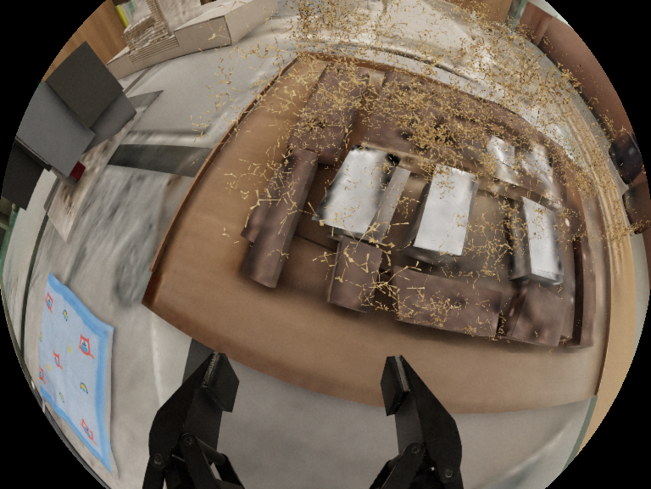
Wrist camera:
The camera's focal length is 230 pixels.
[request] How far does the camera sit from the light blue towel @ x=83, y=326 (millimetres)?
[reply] 164 millimetres
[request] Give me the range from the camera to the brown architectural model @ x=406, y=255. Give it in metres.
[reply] 0.178 metres
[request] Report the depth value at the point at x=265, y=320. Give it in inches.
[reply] 6.7 inches
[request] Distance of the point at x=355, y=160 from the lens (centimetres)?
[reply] 17.1 centimetres
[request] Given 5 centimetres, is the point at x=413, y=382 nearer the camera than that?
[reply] No
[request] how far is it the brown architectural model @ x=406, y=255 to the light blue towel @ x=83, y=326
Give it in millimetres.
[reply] 408 millimetres
